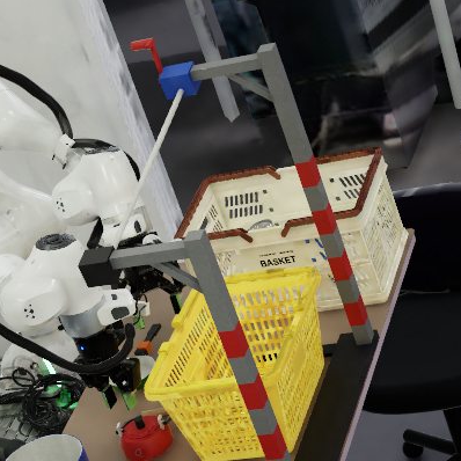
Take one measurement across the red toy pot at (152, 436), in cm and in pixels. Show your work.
Physical size ≈ 9.6 cm
Edges: (120, 445), (171, 431)
Size in pixels = √((171 − 120)² + (445 − 431)²) = 53 px
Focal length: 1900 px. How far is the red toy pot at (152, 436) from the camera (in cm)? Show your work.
Depth = focal length × physical size ÷ size in pixels = 1900 × 9.6 ÷ 53 = 344.2 cm
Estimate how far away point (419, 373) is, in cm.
417.1
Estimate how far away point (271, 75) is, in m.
3.262
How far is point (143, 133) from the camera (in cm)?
494.4
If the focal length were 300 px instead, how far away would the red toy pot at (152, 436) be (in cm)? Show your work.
Depth = focal length × physical size ÷ size in pixels = 300 × 9.6 ÷ 53 = 54.3 cm
